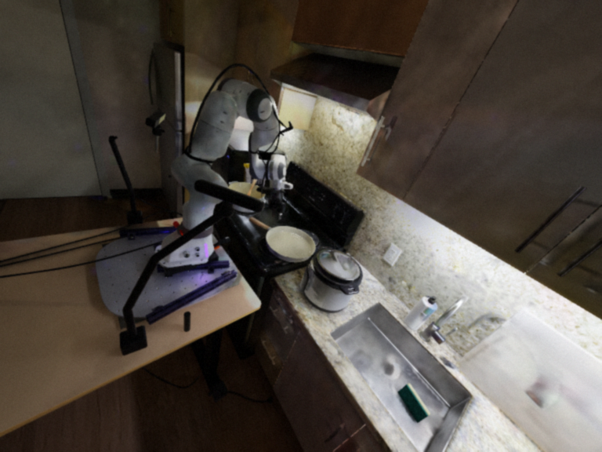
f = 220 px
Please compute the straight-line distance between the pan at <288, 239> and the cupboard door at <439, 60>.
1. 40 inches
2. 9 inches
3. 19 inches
1. 40 inches
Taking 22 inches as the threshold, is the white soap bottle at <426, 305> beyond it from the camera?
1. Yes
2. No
1. Yes
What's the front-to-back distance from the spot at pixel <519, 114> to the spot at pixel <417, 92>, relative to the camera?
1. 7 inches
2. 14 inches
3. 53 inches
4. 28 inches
1. 7 inches
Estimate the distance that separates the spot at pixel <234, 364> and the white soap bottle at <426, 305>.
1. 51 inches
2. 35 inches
1. 51 inches
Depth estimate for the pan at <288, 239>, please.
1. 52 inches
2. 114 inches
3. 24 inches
1. 52 inches
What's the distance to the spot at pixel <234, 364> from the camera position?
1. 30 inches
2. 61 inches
2. 61 inches
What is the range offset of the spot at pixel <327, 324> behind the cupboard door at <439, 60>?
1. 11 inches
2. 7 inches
1. 11 inches
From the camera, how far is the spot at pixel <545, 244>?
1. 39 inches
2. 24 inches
2. 24 inches
